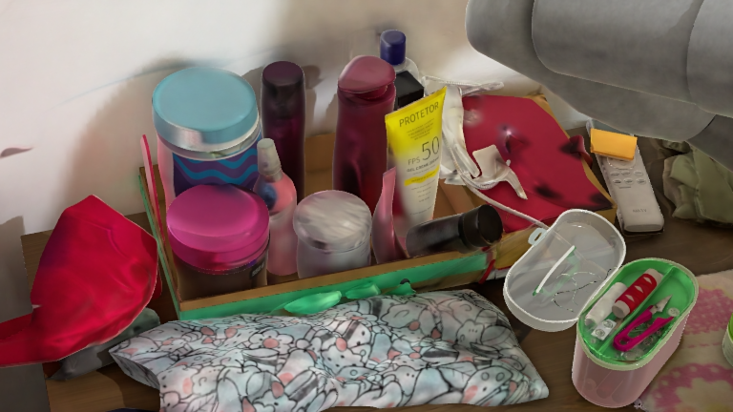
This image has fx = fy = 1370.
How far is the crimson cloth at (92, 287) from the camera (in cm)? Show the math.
Physical size ~ 15.5 cm
Endpoints: (51, 361), (130, 220)
Size in pixels = sqrt((130 - 51)**2 + (361 - 220)**2) = 162 px
Depth = focal length * physical size / size in pixels = 1370 * 15.5 / 162 = 131.1 cm
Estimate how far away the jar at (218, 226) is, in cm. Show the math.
Physical size ~ 10.3 cm
Endpoints: (211, 186), (231, 291)
Size in pixels = sqrt((231 - 211)**2 + (291 - 186)**2) = 107 px
Depth = focal length * physical size / size in pixels = 1370 * 10.3 / 107 = 131.9 cm
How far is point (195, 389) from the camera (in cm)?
119.5
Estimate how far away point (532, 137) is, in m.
1.409
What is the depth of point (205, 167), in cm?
128.2
